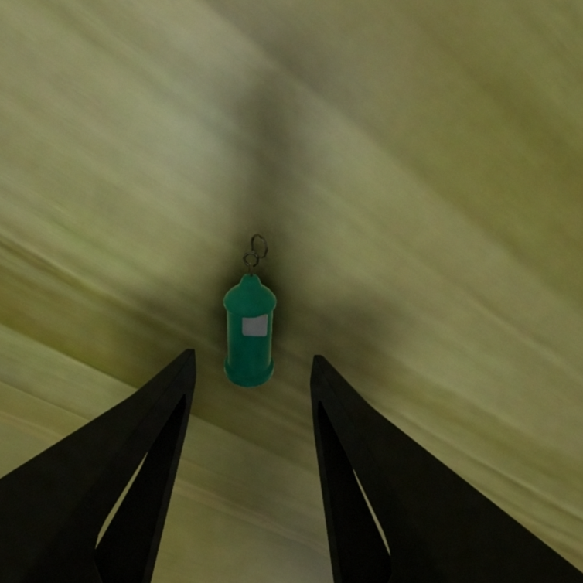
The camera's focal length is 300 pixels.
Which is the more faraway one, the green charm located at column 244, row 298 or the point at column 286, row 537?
The point at column 286, row 537

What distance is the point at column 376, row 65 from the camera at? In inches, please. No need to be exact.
Roughly 3 inches

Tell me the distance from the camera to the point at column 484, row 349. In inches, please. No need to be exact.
Roughly 5 inches

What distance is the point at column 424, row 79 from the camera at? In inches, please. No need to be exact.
Roughly 3 inches

